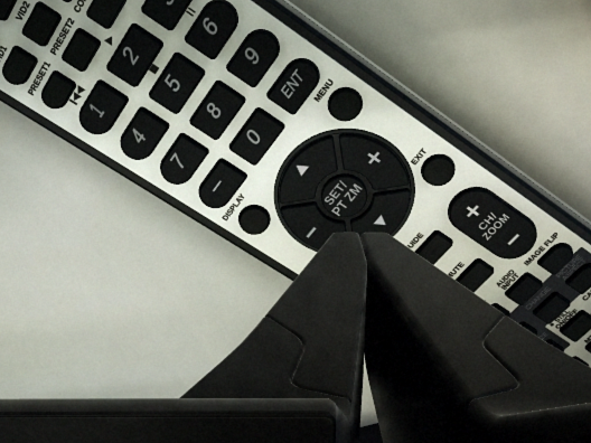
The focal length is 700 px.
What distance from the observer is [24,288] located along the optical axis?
7.50 inches

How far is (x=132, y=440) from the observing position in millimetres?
38

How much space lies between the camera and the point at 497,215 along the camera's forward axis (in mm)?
154

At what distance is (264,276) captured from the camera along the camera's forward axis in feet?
0.62

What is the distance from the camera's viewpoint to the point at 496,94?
0.17 m

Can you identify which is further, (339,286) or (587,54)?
(587,54)

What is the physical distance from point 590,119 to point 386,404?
0.354ft

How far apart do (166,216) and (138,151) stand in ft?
0.12

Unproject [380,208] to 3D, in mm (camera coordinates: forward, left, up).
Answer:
(153, -18, 3)

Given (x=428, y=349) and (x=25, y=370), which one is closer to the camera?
(x=428, y=349)

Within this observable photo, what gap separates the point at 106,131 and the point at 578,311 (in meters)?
0.12

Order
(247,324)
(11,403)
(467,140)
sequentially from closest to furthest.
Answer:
(11,403)
(467,140)
(247,324)

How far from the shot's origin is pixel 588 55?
0.16 meters

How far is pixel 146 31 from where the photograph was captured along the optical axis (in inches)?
5.37

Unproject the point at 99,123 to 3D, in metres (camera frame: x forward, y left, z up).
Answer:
(0.144, 0.041, 0.020)

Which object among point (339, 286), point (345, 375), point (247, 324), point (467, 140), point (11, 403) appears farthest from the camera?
point (247, 324)

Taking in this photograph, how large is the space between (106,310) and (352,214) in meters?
0.08

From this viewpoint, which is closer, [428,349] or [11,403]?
[11,403]

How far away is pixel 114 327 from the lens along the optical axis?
197mm

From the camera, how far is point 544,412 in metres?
0.05

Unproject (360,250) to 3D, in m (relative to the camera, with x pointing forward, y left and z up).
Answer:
(0.100, -0.009, -0.004)

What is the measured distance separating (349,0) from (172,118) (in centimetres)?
4.8

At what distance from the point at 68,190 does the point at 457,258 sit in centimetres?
9.7
